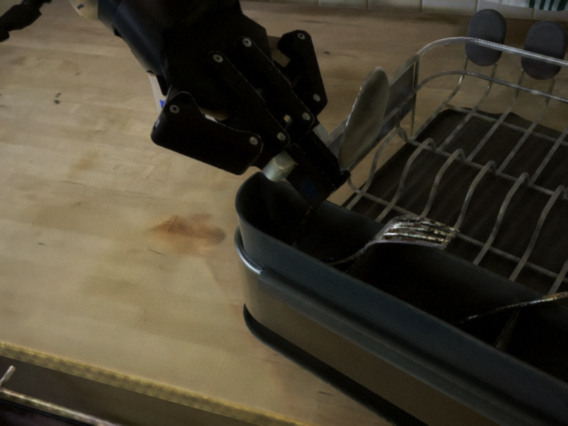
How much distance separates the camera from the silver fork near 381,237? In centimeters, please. The camera is separated from the silver fork near 381,237 by 37.1 cm.
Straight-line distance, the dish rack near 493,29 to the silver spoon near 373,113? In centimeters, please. The estimated distance from the silver spoon near 373,113 to the dish rack near 493,29 is 36.9 cm.
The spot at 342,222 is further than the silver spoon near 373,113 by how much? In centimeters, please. From the viewpoint, the spot at 342,222 is farther than the silver spoon near 373,113 by approximately 10.3 cm.
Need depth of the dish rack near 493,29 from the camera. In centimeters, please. The estimated depth of the dish rack near 493,29 from the camera is 62.6 cm.
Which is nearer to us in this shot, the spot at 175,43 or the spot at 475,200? Comparing how far the spot at 175,43 and the spot at 475,200 are from the camera, the nearer is the spot at 175,43.
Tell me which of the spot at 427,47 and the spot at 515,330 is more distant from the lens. Between the spot at 427,47 and the spot at 515,330, the object deeper in the scene is the spot at 427,47.
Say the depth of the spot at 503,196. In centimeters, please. The z-distance from the camera to the spot at 503,196 is 58.0 cm.
